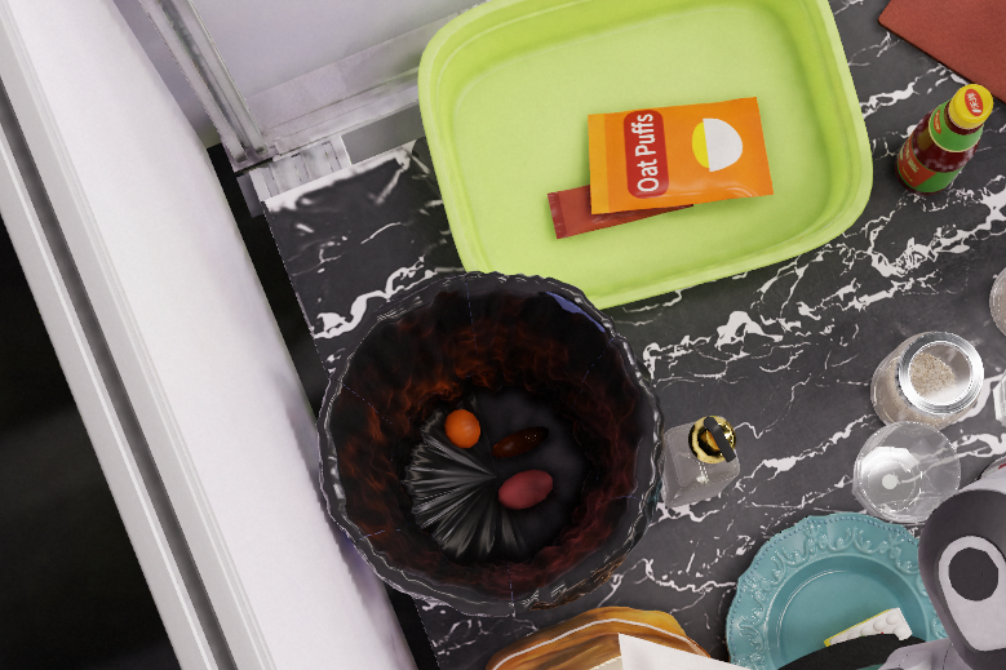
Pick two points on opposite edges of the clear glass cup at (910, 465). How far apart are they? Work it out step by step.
Real span ≈ 8.9 cm
Opposite edges: (865, 509), (943, 435)
Span in pixels = √((943 − 865)² + (509 − 435)²) = 108 px
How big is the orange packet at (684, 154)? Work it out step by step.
Real span ≈ 15.3 cm
Opposite edges: (590, 164), (765, 146)
Span in pixels = √((765 − 590)² + (164 − 146)²) = 176 px
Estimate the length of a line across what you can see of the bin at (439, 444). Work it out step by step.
Real span ≈ 25.4 cm
Opposite edges: (317, 444), (665, 444)
Span in pixels = 665 − 317 = 348 px
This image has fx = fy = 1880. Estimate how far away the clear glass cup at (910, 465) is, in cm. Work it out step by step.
Distance from the camera = focal length × real span / span in pixels = 1880 × 8.9 / 108 = 154.9 cm
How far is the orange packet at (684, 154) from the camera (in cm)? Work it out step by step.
Distance from the camera = focal length × real span / span in pixels = 1880 × 15.3 / 176 = 163.4 cm
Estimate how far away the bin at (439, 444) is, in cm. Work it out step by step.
Distance from the camera = focal length × real span / span in pixels = 1880 × 25.4 / 348 = 137.2 cm
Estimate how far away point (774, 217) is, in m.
1.663
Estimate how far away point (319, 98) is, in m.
1.729
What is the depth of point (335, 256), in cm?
168.4
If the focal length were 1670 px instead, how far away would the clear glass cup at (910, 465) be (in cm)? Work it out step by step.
Distance from the camera = focal length × real span / span in pixels = 1670 × 8.9 / 108 = 137.6 cm
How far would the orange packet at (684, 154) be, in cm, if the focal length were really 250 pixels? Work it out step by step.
Distance from the camera = focal length × real span / span in pixels = 250 × 15.3 / 176 = 21.7 cm
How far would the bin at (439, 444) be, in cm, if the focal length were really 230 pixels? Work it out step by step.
Distance from the camera = focal length × real span / span in pixels = 230 × 25.4 / 348 = 16.8 cm
